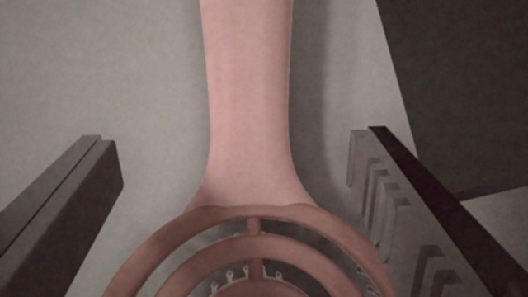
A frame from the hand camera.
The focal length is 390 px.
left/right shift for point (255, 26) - 0.2 inches to the right
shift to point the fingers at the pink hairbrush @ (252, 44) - 0.1 inches to the right, 0.7 inches up
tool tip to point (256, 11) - 1.4 inches
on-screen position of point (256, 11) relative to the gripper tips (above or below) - above
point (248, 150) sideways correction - 0.1 inches to the right
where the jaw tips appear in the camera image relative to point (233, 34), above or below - below
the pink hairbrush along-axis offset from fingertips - 0.9 inches
